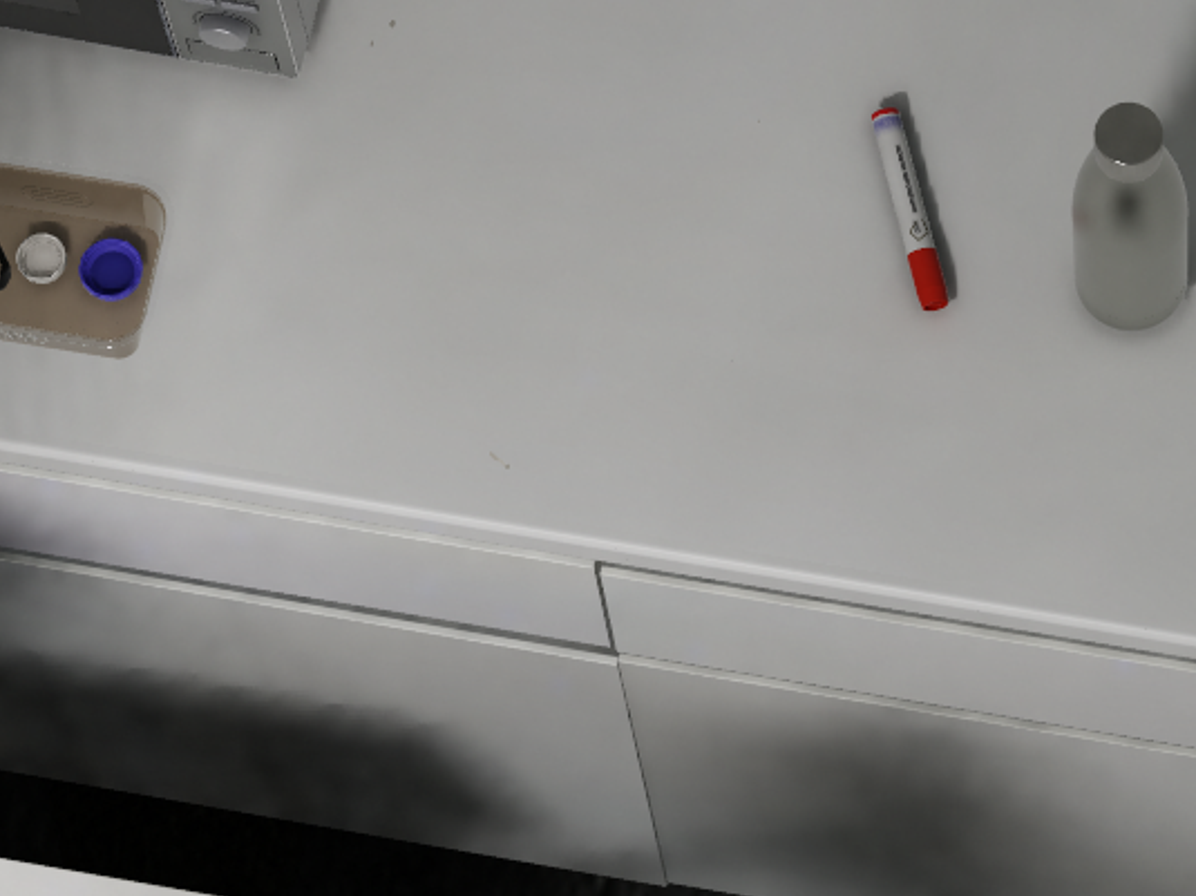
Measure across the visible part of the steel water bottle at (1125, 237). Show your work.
Actual size: about 6.8 cm
Edge pixels: (1073, 237), (1187, 237)
Size in pixels = 1187 - 1073 = 114 px
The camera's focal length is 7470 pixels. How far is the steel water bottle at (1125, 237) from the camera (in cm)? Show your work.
Depth = focal length * actual size / size in pixels = 7470 * 6.8 / 114 = 445.6 cm
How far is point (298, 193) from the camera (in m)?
4.668
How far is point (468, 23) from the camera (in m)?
4.702
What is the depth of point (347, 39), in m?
4.704
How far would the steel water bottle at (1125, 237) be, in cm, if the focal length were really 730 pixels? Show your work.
Depth = focal length * actual size / size in pixels = 730 * 6.8 / 114 = 43.5 cm
